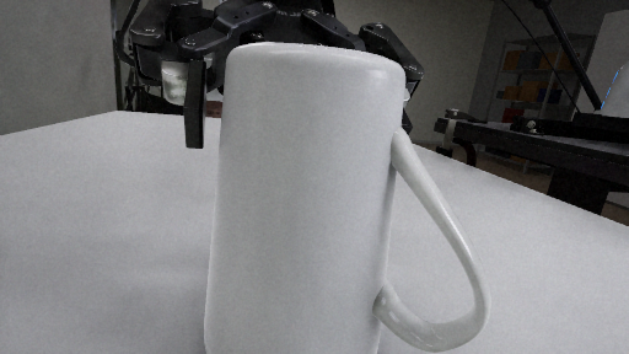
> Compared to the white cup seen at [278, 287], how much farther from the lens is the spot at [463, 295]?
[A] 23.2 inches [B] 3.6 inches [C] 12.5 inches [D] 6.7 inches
[B] 3.6 inches
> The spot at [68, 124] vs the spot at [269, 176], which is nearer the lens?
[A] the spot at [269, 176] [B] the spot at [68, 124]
[A] the spot at [269, 176]
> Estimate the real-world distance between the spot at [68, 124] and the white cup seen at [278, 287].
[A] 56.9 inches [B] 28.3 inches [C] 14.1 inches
[B] 28.3 inches
